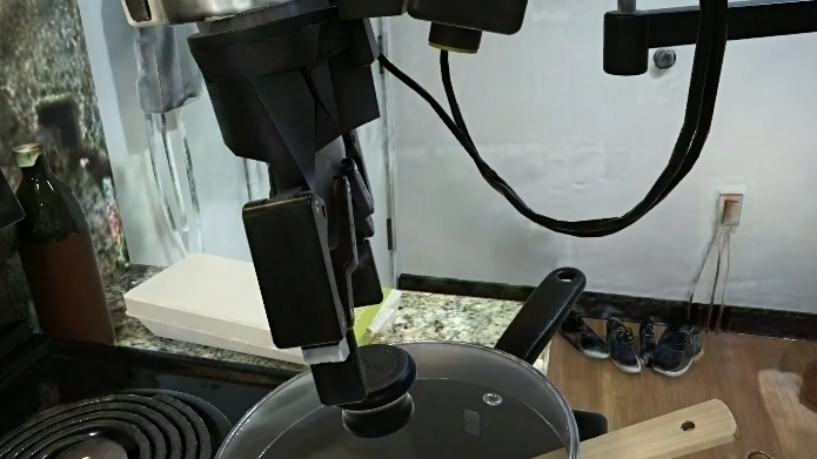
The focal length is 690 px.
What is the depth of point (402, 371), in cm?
35.1
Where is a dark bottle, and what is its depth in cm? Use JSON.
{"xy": [54, 218], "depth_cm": 72.8}
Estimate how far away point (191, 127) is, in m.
1.227
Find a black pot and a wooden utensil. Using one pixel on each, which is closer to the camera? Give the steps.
Black pot: pixel (546, 299), depth ≈ 55.7 cm
Wooden utensil: pixel (705, 423), depth ≈ 35.6 cm
Compare the depths: 35.6 < 55.7
Closer: wooden utensil
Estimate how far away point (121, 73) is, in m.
1.041
